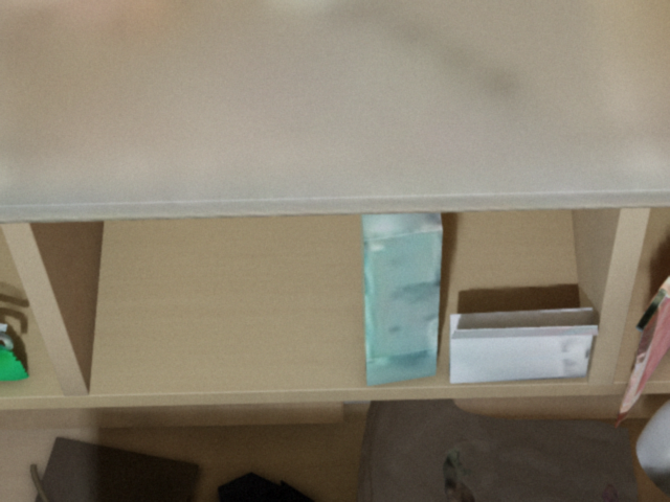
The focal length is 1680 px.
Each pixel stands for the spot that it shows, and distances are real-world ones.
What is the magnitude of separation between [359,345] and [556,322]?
0.536 ft

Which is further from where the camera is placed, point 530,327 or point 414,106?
point 530,327

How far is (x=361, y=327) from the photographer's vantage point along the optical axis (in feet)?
4.168

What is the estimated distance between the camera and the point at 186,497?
5.612 ft

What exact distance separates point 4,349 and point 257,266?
0.207 m

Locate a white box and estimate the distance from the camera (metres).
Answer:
(476,339), 1.183 metres

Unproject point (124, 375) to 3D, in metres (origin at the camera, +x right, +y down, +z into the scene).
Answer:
(-0.158, 0.094, 1.257)

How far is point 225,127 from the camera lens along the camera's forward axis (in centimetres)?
104.1

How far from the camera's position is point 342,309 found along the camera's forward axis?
1280 millimetres

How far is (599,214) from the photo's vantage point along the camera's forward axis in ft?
3.766

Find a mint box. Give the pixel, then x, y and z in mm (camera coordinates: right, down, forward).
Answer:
(396, 288), at (41, 25, 1135)

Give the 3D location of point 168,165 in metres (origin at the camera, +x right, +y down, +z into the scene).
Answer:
(-0.102, -0.052, 1.027)

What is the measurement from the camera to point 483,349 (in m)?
1.197

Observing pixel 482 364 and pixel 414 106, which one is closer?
pixel 414 106

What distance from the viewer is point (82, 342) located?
1226mm

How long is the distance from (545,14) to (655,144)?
0.399ft

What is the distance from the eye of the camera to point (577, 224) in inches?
50.44

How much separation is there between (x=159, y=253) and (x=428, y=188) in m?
0.363

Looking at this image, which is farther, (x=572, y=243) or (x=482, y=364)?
(x=572, y=243)
